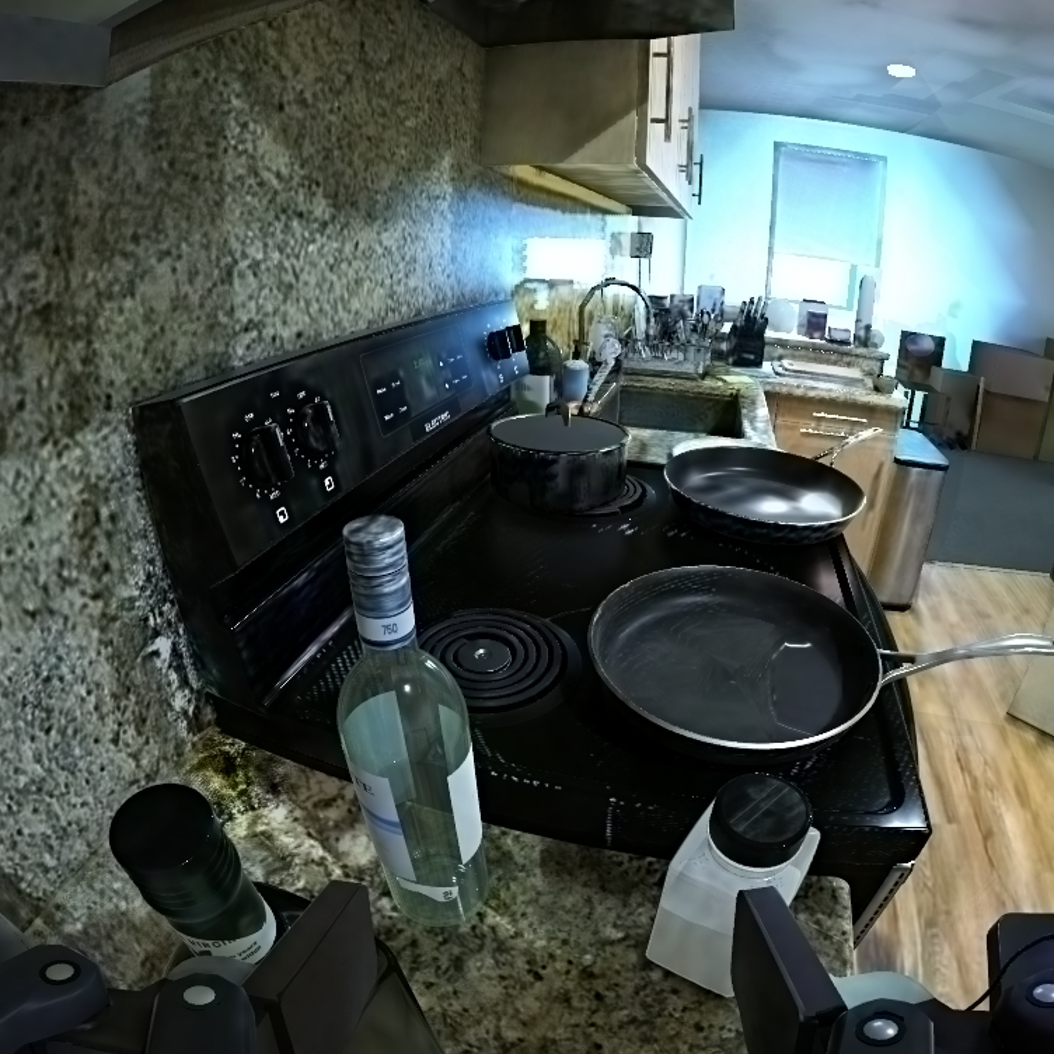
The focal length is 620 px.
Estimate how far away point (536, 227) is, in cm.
133.1
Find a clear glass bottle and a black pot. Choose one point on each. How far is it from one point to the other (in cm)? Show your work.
Clear glass bottle: pixel (401, 707), depth: about 28.9 cm
Black pot: pixel (547, 477), depth: about 85.4 cm
Offset across the image: about 13.7 cm
Depth offset = 85.4 - 28.9 = 56.5 cm
Distance = sqrt(offset across the image^2 + depth offset^2) = sqrt(13.7^2 + 56.5^2) = 58.1 cm
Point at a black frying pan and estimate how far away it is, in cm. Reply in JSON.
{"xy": [760, 510], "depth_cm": 91.1}
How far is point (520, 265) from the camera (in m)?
1.274
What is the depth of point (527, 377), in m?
1.280
